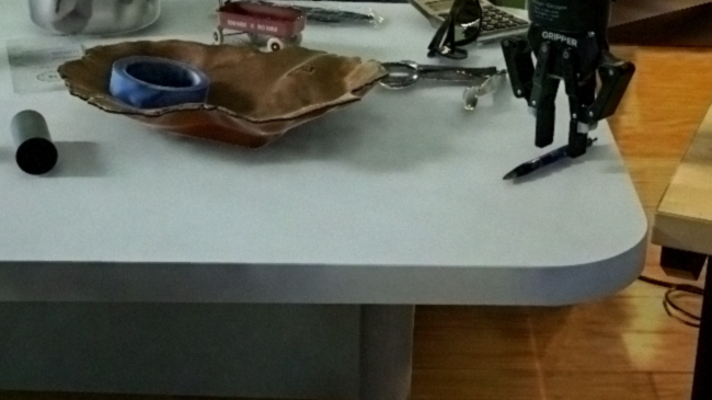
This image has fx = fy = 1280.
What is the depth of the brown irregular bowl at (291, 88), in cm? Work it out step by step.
Real size ≈ 27.2 cm
Opposite edges: (67, 85), (357, 101)
Apparent size = sqrt((357 - 67)^2 + (101 - 85)^2) = 290 px
Distance = focal length * real size / apparent size = 1280 * 27.2 / 290 = 120.1 cm
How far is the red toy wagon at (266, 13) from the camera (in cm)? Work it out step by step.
Real size ≈ 10.4 cm
Opposite edges: (218, 7), (305, 18)
Apparent size = sqrt((305 - 218)^2 + (18 - 7)^2) = 88 px
Distance = focal length * real size / apparent size = 1280 * 10.4 / 88 = 151.3 cm
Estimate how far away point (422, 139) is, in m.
1.254
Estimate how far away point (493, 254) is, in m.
1.030
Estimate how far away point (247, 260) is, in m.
1.003
